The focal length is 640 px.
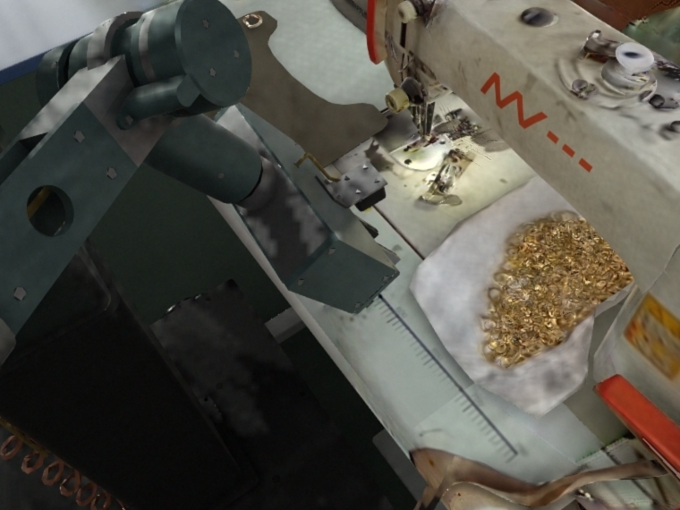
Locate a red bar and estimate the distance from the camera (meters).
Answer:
(613, 389), 0.452 meters

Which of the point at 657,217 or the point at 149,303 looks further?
the point at 149,303

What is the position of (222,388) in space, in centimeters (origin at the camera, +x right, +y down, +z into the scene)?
(-19.8, 22.5, 107.0)

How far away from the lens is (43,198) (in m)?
0.239

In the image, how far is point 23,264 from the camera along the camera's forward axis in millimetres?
217

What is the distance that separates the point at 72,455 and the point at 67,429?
5.3 centimetres

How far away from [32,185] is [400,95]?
0.372 m

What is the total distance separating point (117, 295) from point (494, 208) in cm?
35.4

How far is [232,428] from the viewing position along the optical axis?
1.030 m

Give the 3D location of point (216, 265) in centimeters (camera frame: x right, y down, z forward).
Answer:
(-29.8, 2.5, 154.2)

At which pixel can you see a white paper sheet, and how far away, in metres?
(445,278), 0.568 metres

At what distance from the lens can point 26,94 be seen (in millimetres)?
1952

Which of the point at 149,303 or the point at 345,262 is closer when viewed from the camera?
the point at 345,262

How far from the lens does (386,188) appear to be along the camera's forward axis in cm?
65.2

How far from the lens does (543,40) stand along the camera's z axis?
433 mm

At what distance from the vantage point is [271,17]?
828 millimetres

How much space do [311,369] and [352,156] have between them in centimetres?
77.7

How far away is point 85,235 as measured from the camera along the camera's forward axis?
0.782 feet

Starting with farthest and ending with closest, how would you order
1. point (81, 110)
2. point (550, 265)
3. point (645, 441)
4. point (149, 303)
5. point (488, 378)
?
point (149, 303)
point (550, 265)
point (488, 378)
point (645, 441)
point (81, 110)
